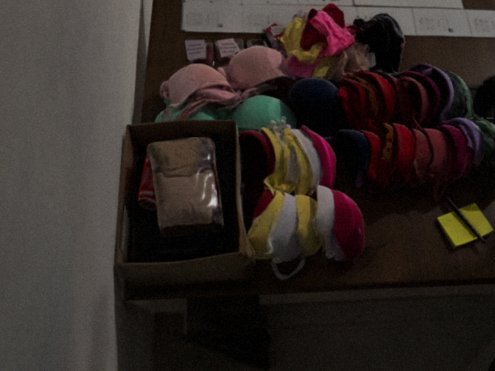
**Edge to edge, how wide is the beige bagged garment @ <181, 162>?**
~0.4 feet

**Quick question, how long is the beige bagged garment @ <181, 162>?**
~0.7 feet

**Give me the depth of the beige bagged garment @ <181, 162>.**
~4.6 feet

